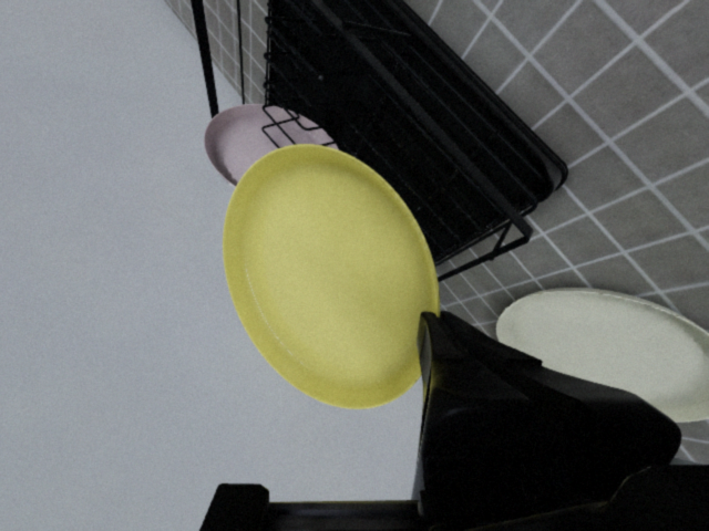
**Compute the depth of the black dish rack located at (365, 54) in camera coordinates. Use mm.**
150 mm

**dist the yellow plate located at (334, 320) to the black dish rack located at (365, 54)? Use mm.**
189 mm

**Camera distance of the yellow plate located at (334, 320)? Use mm.**
170 mm

